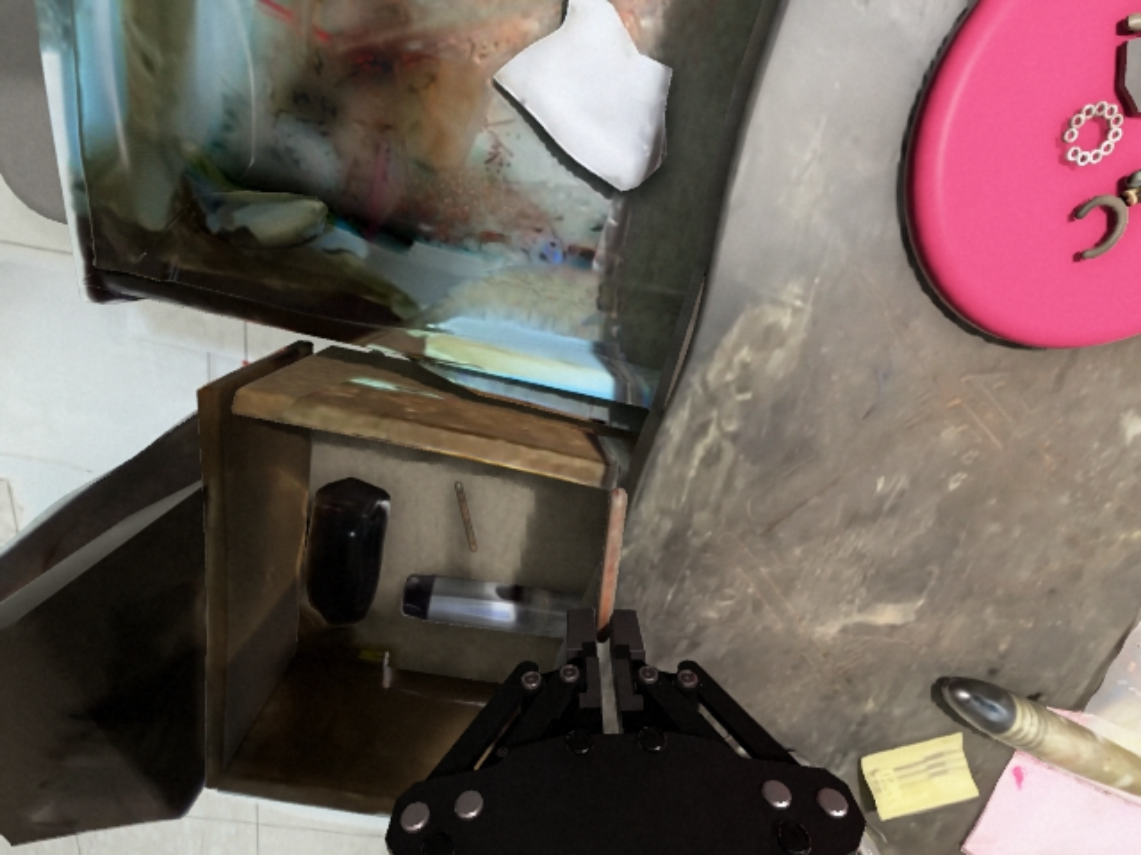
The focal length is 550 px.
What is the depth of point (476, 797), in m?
0.11
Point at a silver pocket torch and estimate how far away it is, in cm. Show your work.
Position in the image: (464, 608)
Edge pixels: (488, 628), (494, 582)
Size in the image = √((494 - 488)² + (628 - 582)²) = 46 px
Real size ≈ 2.7 cm
Depth = focal length · real size / size in the image = 550 · 2.7 / 46 = 32.3 cm
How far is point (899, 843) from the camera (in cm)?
27.7
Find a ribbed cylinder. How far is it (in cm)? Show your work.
Position in the image: (1120, 772)
Edge pixels: (1035, 757), (1057, 713)
Size in the image = √((1057 - 1035)² + (757 - 713)²) = 49 px
Real size ≈ 2.1 cm
Depth = focal length · real size / size in the image = 550 · 2.1 / 49 = 23.6 cm
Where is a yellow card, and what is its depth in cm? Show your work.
Position in the image: (927, 768)
Edge pixels: (872, 790), (967, 767)
Size in the image = √((967 - 872)² + (790 - 767)²) = 98 px
Real size ≈ 4.5 cm
Depth = focal length · real size / size in the image = 550 · 4.5 / 98 = 25.3 cm
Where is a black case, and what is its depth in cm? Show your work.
Position in the image: (362, 517)
Edge pixels: (307, 546), (383, 558)
Size in the image = √((383 - 307)² + (558 - 546)²) = 77 px
Real size ≈ 4.4 cm
Depth = focal length · real size / size in the image = 550 · 4.4 / 77 = 31.4 cm
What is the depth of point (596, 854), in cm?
9.8
